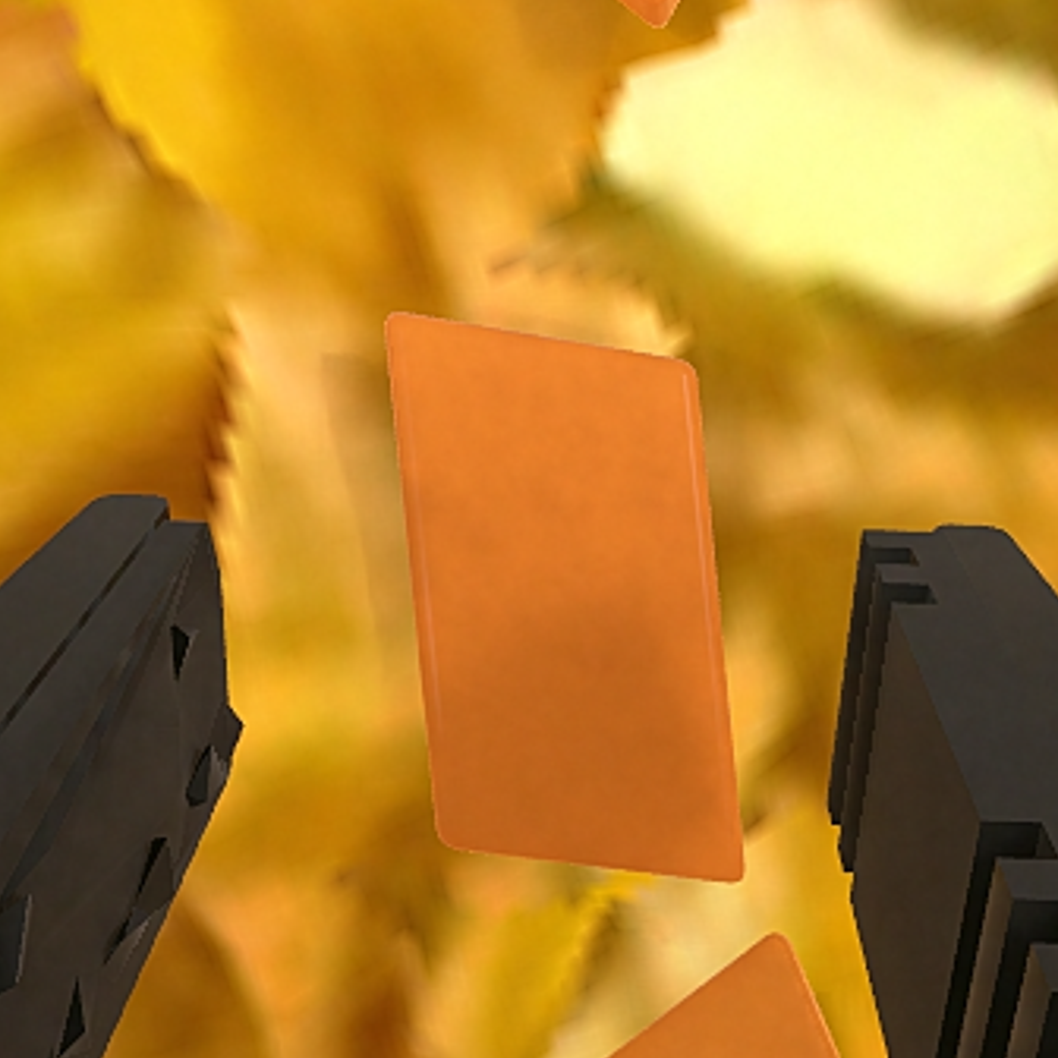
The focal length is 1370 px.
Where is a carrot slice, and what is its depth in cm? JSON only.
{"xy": [562, 738], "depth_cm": 8.7}
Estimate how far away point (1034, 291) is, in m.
0.09
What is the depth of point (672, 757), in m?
0.09
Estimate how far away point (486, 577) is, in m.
0.09
